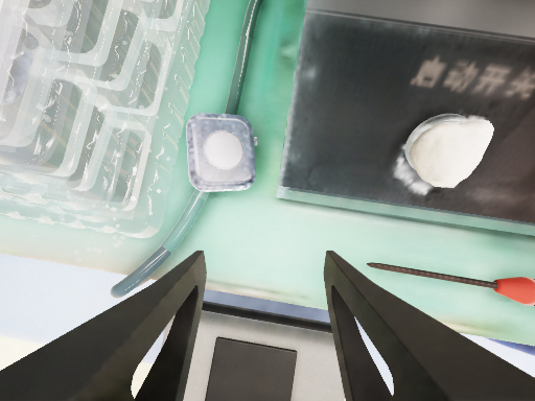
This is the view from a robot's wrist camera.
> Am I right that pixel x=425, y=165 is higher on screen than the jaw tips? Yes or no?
yes
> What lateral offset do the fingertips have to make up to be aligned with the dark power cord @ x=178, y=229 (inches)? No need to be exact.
left by 2in
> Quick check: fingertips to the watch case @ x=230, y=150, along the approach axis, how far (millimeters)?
56mm
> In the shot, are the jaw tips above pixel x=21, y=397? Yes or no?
yes
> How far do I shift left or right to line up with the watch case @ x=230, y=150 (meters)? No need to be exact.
left by 0.02m
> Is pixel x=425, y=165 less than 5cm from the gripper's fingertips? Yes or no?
no
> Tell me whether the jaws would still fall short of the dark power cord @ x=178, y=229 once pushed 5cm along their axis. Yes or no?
no
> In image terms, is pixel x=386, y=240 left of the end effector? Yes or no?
no
